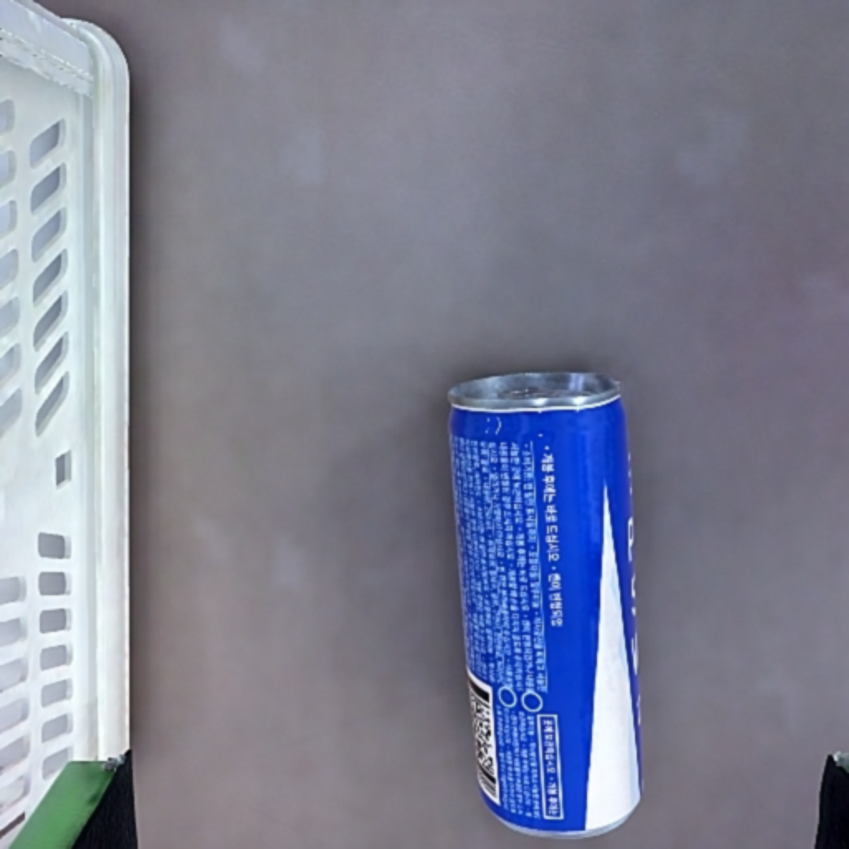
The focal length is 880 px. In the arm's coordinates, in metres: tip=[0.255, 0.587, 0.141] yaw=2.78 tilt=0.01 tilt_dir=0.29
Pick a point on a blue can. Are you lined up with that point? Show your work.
Blue can: at (551, 607)
Where the gripper would land: (447, 465)
Offset right in the picture ~ 0.027 m
Offset up in the picture ~ -0.027 m
Picture right, in the arm's axes = (cos(yaw), sin(yaw)) = (cos(2.78), sin(2.78)) = (-0.935, 0.354)
Picture up, in the arm's axes = (-sin(yaw), cos(yaw)) = (-0.354, -0.935)
Move = offset right * picture right + offset up * picture up = 0.027 * (-0.935, 0.354) + (-0.027) * (-0.354, -0.935) = (-0.016, 0.035) m
Target = tip + move = (0.255, 0.587) + (-0.016, 0.035) = (0.239, 0.622) m
Length of the move = sqrt((-0.016)**2 + 0.035**2) = 0.038 m
Lined up (within 0.02 m)? 0.038 >= 0.02, so no
